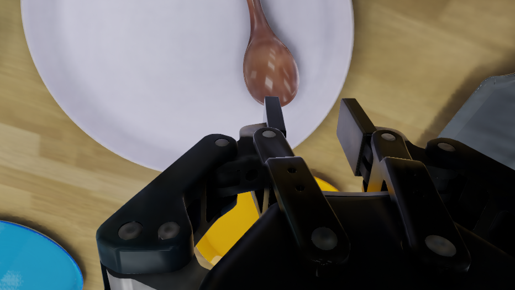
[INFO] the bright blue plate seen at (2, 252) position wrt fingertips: 33.1 cm to the left / 25.8 cm down / 13.9 cm forward
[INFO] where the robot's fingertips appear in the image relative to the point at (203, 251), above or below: above
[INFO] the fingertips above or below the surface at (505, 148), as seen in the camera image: above
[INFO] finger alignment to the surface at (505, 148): 18.7 cm to the right / 7.4 cm down
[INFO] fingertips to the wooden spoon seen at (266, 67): 10.8 cm
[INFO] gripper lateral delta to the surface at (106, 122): 16.0 cm to the left
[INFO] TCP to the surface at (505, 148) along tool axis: 9.2 cm
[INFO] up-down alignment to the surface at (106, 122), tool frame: 6.4 cm down
